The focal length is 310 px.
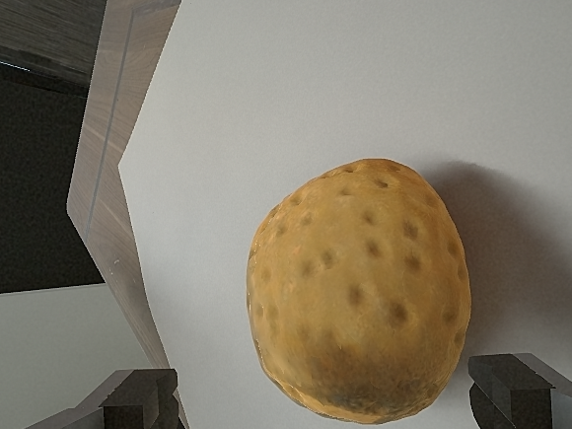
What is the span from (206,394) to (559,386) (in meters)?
0.29

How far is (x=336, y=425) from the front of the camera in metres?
0.20

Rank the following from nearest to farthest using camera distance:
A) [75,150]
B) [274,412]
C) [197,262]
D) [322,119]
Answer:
[322,119] → [274,412] → [197,262] → [75,150]

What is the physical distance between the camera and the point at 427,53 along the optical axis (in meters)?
0.17

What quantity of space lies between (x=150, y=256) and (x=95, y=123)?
474 millimetres

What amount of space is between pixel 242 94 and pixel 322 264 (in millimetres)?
230

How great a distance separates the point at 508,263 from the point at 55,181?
200.3 centimetres

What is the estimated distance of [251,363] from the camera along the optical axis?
0.26 metres

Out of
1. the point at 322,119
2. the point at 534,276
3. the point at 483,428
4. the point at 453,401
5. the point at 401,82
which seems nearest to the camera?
the point at 483,428

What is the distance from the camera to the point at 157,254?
14.55 inches

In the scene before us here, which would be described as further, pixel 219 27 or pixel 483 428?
pixel 219 27

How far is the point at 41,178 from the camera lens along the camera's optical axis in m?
1.62

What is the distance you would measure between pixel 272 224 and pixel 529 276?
11.3 cm

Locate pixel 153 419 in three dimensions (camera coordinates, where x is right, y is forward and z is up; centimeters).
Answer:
(-2.9, 7.6, -4.5)

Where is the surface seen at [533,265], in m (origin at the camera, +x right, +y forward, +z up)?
(0.107, 0.131, -0.022)

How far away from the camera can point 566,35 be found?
4.82 inches

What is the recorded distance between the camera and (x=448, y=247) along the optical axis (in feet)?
0.35

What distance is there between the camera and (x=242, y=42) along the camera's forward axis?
0.29 meters

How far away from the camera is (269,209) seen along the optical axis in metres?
0.25

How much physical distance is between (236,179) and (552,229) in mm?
229

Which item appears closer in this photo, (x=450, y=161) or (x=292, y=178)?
(x=450, y=161)

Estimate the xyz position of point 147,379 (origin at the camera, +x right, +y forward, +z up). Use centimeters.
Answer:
(-3.3, 8.1, -3.9)

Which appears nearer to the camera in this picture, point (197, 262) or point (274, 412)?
point (274, 412)
